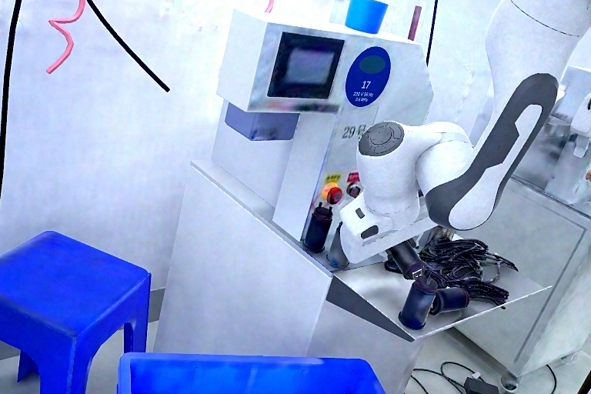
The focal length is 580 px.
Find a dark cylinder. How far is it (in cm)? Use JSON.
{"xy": [419, 298], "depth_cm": 93.4}
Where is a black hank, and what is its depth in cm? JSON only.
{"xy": [468, 285], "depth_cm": 110.9}
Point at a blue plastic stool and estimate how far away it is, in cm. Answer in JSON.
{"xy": [65, 309], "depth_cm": 113.2}
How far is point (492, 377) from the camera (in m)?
2.092
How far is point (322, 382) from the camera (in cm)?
103.7
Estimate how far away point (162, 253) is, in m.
1.825
